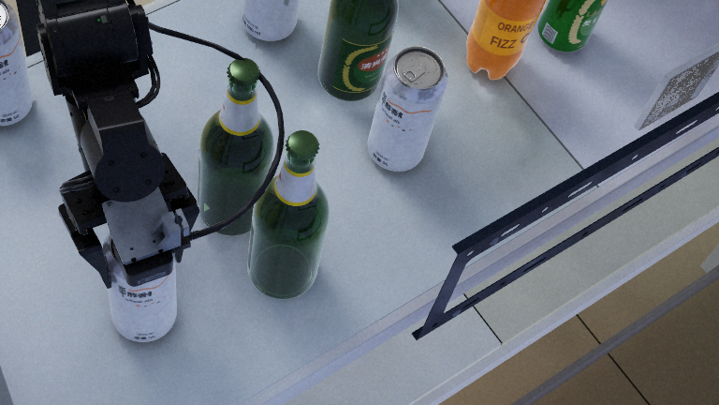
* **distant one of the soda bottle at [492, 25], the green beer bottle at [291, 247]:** the soda bottle
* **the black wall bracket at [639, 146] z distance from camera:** 1193 mm
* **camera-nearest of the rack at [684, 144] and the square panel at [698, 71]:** the square panel
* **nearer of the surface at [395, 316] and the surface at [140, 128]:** the surface at [140, 128]
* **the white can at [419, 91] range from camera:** 1228 mm
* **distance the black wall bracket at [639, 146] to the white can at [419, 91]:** 229 mm
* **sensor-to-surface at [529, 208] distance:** 1135 mm
